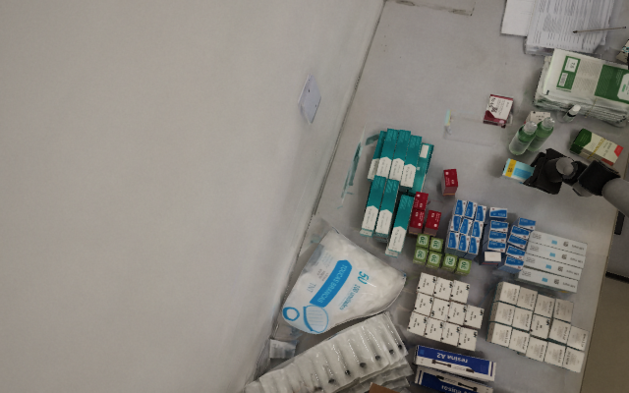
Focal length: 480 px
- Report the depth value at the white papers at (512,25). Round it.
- approx. 1.5 metres
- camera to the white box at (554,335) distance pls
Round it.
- approx. 1.2 metres
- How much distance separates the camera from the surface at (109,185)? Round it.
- approx. 0.5 metres
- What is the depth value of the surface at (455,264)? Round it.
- approx. 1.3 metres
